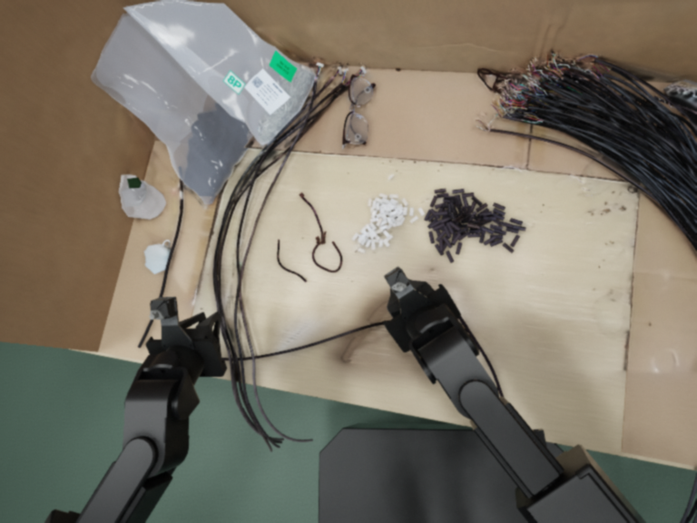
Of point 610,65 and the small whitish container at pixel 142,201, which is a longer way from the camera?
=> The small whitish container at pixel 142,201.
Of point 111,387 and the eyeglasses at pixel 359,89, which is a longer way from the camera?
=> Point 111,387.
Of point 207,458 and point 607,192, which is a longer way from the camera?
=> Point 207,458.
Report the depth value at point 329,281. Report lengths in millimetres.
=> Approx. 913 mm.
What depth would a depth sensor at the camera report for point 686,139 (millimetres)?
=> Approx. 808 mm.
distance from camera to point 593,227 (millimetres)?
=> Approx. 843 mm.
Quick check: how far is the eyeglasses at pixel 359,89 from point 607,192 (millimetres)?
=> Approx. 462 mm.
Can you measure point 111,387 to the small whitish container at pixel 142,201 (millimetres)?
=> Approx. 1042 mm.
